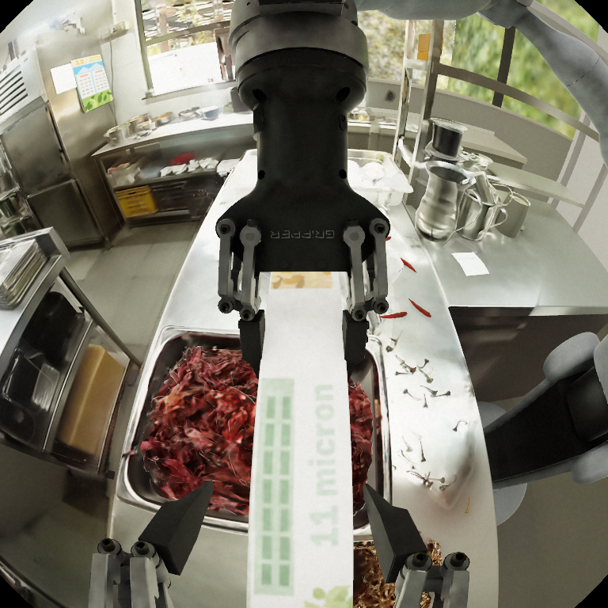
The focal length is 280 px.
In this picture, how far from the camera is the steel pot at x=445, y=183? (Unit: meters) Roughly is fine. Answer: 0.55m
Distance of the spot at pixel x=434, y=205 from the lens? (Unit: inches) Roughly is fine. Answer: 24in
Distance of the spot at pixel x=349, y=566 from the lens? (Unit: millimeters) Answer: 94mm
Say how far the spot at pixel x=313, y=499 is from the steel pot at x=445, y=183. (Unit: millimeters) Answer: 659mm
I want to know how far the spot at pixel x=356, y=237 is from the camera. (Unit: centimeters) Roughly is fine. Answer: 13cm
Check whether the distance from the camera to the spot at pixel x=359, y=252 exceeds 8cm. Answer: yes
